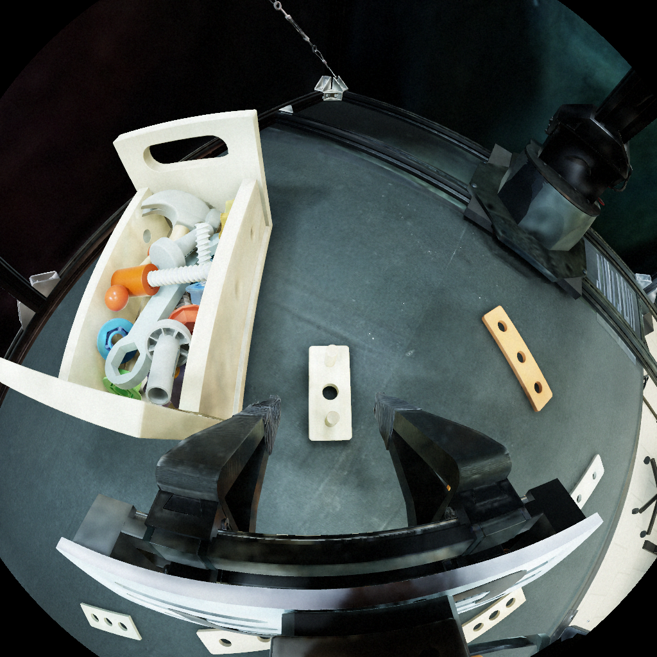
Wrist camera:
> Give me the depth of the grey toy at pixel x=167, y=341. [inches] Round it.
It's 6 in away.
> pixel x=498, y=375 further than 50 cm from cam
nope
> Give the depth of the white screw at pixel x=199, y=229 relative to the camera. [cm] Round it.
I'd estimate 17 cm.
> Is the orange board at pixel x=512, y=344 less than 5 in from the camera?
nope
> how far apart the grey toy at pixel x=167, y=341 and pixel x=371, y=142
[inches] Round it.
About 14 in, straight-line.
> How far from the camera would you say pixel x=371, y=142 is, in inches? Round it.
About 12 in.
